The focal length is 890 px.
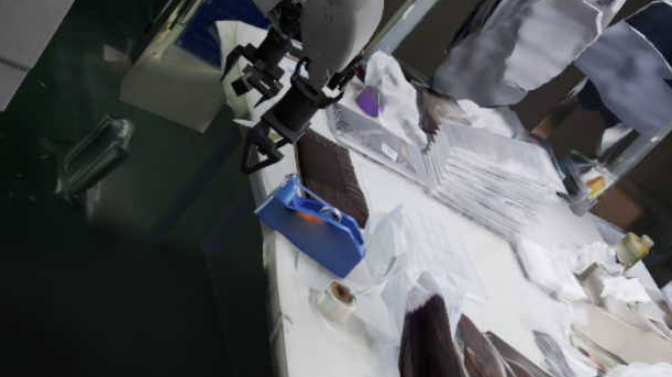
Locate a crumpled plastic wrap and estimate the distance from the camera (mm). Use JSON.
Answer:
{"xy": [395, 111], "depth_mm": 2469}

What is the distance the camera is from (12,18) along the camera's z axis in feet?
5.284

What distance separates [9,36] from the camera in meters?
1.635

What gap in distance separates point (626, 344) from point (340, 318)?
3.576 feet

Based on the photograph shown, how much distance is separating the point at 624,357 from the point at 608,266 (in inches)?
13.26

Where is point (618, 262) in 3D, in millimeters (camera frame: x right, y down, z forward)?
(828, 216, 2594)

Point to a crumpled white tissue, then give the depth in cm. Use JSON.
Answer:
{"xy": [618, 292], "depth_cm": 242.1}

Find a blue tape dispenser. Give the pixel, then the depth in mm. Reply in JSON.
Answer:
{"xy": [305, 228], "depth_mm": 1735}

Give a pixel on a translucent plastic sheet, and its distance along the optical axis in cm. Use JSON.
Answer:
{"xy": [387, 256], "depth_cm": 172.4}

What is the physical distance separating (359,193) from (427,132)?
0.624 meters

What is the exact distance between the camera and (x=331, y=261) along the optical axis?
1.748 meters

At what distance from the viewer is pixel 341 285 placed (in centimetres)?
167.7

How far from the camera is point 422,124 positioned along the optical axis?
259.1 cm

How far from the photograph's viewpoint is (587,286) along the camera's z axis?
2491mm

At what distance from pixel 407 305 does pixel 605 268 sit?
3.630ft

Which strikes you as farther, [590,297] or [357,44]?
[590,297]

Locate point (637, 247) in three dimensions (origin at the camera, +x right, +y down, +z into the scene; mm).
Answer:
(907, 179, 2666)

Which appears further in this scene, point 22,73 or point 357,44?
point 22,73

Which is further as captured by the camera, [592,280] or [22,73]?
[592,280]

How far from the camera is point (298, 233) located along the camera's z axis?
174.0cm

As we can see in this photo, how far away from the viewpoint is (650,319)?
2.460m
